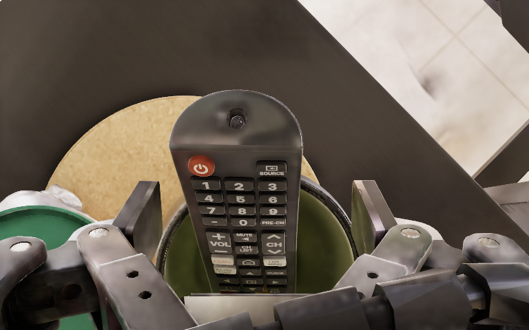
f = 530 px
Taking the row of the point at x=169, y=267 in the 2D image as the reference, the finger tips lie above it.
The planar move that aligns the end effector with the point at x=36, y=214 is 0.11 meters to the left and 0.03 meters down.
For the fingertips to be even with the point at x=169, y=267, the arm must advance 0.07 meters.
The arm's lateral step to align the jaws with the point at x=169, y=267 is 0.05 meters to the left.
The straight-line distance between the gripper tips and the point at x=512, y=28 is 0.42 meters.
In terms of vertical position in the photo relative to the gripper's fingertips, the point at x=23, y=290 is further down.
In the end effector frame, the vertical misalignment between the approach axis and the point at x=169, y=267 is 0.08 meters down.
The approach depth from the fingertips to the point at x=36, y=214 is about 0.05 meters.
